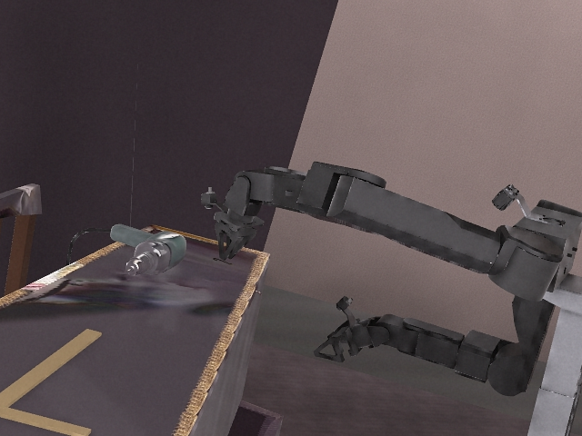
Q: Let me know the depth of point column 175, row 305.
[1] 2.74 metres
[2] 5.65 metres
A: [1]
Q: Tell me if the power drill at column 165, row 245 is farther away than point column 162, row 350.
[1] Yes
[2] No
A: [1]
Q: Which of these two is further from the camera: point column 457, row 262, point column 332, row 357?
[1] point column 457, row 262
[2] point column 332, row 357
A: [2]
Q: Work out how far point column 541, row 223 is from the camera's viewpoint.
[1] 2.99 metres
[2] 4.99 metres
A: [1]
Q: How far from the power drill at column 165, row 245 is point column 332, row 357?
[1] 0.72 metres
[2] 1.04 metres
[3] 0.50 metres
A: [1]
Q: Find the real distance, not the image one, between point column 162, row 350 and point column 457, row 262.
[1] 0.39 metres
[2] 0.66 metres
[3] 0.23 metres
A: [2]
Q: Depth comparison between point column 92, row 428 and point column 158, row 342: which is farther?
[1] point column 92, row 428
[2] point column 158, row 342
A: [2]
